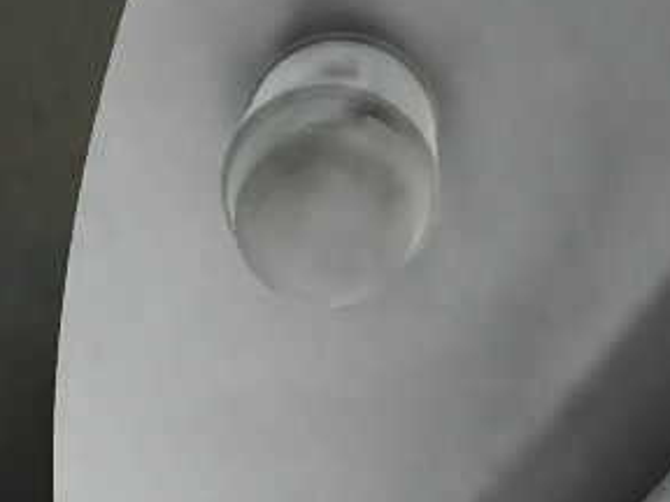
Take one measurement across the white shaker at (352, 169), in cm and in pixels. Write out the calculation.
True size ≈ 3.7 cm
Edge pixels: (221, 169), (436, 169)
Size in pixels = 436 - 221 = 215 px
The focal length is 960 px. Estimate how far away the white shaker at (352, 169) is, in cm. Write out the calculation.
Depth = focal length · true size / size in pixels = 960 · 3.7 / 215 = 16.5 cm
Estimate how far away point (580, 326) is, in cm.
23.3
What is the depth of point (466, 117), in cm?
21.8
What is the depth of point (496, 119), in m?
0.218
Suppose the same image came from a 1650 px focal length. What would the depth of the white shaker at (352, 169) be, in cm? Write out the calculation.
Depth = focal length · true size / size in pixels = 1650 · 3.7 / 215 = 28.4 cm
